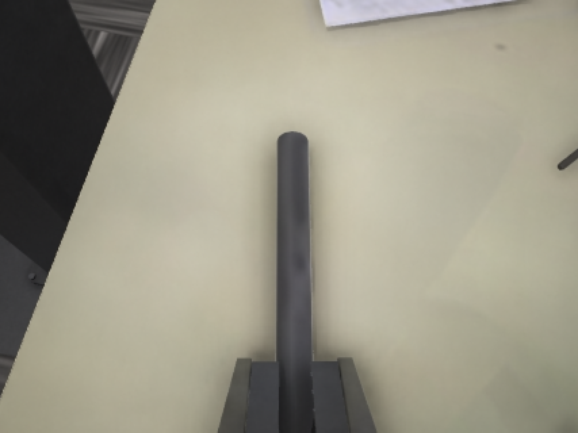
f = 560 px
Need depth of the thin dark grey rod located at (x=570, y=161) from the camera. 197 mm
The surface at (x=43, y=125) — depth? 516 mm
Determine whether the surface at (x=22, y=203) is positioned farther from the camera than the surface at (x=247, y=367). Yes
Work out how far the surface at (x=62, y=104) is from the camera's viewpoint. 542 mm
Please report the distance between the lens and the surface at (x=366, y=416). 134 mm
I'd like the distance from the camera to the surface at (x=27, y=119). 488 mm
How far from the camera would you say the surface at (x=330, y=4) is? 223 mm
